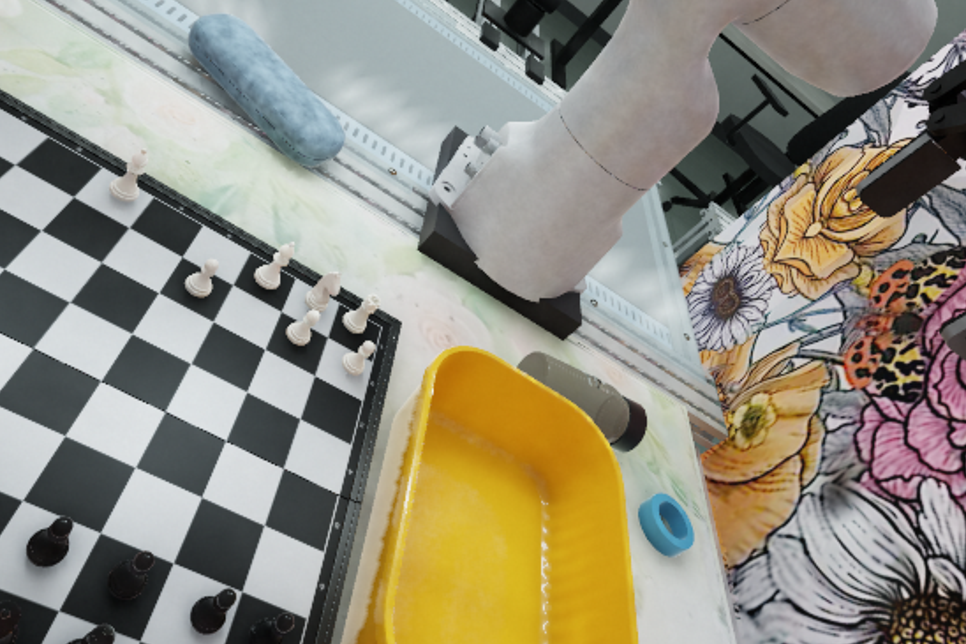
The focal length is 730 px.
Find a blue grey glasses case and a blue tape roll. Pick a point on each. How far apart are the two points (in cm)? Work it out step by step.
Blue grey glasses case: pixel (295, 120), depth ≈ 60.3 cm
Blue tape roll: pixel (683, 540), depth ≈ 58.4 cm
Gap across the image ≈ 46.5 cm
Depth gap = 60.3 − 58.4 = 1.9 cm
Straight-line distance = √(gap across the image² + depth gap²) = √(46.5² + 1.9²) = 46.5 cm
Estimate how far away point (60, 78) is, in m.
0.518
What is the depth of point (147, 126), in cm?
54.1
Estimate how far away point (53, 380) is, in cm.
35.8
